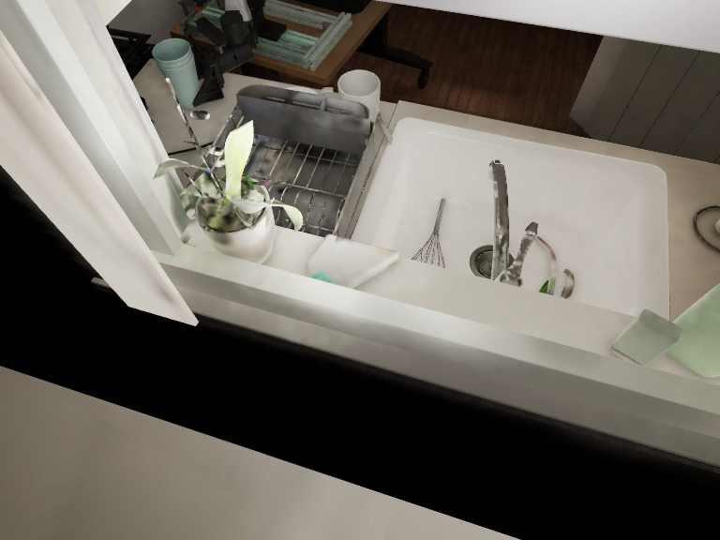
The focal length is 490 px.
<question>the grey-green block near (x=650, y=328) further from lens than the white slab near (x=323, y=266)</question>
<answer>No.</answer>
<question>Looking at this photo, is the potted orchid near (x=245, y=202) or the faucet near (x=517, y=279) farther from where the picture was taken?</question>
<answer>The faucet.</answer>
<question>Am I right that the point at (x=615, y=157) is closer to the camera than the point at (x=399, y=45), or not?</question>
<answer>Yes.</answer>
